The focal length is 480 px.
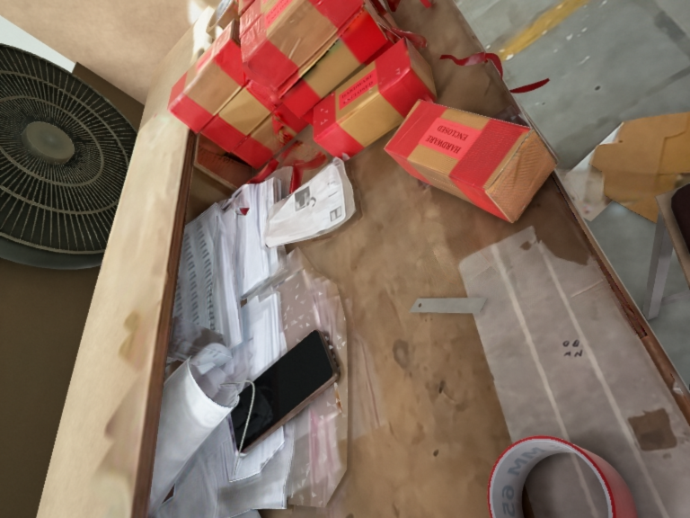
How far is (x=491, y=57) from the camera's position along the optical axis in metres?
0.651

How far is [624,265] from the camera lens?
118.1cm

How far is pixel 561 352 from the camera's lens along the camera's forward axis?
1.415ft

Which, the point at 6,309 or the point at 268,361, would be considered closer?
the point at 268,361

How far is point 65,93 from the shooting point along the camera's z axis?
111.4cm

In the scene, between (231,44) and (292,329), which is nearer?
(292,329)

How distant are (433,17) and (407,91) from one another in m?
0.201

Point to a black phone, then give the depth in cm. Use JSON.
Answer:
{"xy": [286, 398], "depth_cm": 60.5}

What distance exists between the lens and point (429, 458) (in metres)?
0.474

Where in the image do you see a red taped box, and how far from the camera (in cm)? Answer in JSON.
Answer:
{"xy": [490, 178], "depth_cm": 48.0}

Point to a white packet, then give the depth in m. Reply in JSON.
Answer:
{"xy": [306, 205], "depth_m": 0.764}

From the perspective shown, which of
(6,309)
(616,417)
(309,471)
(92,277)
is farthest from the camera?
(92,277)

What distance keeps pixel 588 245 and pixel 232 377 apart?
498 mm

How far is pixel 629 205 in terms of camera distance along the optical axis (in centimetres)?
122.9

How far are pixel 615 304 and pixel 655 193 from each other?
0.969m

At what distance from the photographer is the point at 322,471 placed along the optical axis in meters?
0.537

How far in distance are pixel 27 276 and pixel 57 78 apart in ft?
1.669

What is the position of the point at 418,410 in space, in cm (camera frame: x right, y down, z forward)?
(7.7, 15.9, 50.5)

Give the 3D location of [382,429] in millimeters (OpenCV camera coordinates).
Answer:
(41, 185, 525)

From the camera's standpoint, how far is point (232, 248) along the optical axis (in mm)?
820
